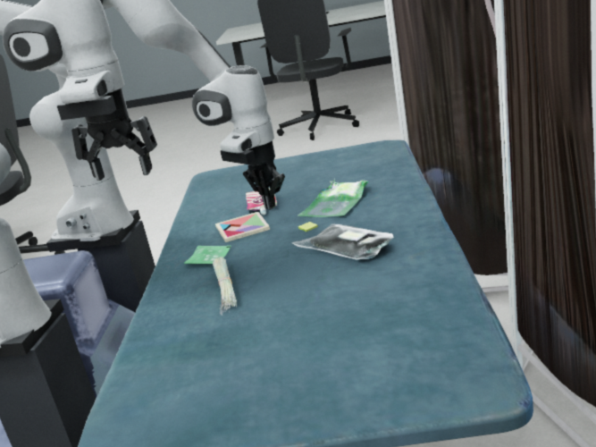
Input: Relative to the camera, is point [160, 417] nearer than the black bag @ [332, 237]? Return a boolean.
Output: True
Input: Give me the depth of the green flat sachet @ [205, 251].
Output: 1.64 m
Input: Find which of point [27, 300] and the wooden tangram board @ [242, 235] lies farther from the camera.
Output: The wooden tangram board @ [242, 235]
